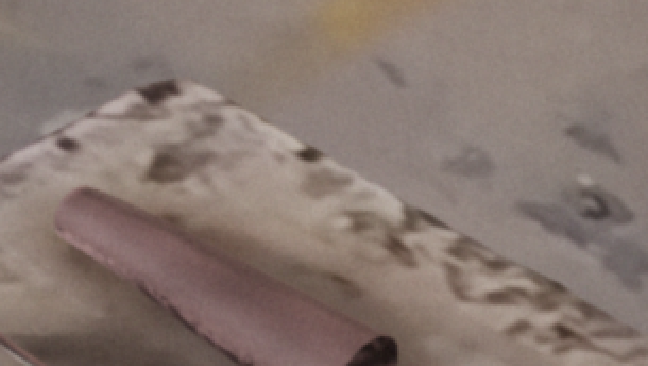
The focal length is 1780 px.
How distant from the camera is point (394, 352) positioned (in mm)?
568

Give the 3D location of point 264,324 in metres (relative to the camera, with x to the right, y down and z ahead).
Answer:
(-0.019, 0.045, 0.563)

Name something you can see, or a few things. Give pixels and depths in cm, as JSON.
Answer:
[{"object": "pink cylinder", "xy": [313, 343], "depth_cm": 55.3}]

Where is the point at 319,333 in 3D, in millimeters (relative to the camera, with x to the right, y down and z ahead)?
(-1, 47, 555)

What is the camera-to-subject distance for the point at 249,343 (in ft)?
1.85

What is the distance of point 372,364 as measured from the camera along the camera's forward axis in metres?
0.57

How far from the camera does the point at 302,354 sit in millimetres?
553

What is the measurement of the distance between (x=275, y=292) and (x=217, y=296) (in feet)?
0.06

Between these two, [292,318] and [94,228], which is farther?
[94,228]

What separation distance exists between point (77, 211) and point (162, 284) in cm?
4.7

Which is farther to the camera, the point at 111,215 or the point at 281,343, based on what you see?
the point at 111,215

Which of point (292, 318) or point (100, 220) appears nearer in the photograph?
point (292, 318)

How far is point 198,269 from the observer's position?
58.4 cm

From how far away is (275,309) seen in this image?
565 mm

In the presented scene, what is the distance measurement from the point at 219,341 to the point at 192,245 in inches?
1.44

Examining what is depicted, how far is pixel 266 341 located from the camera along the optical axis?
0.56 meters

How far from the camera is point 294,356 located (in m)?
0.55
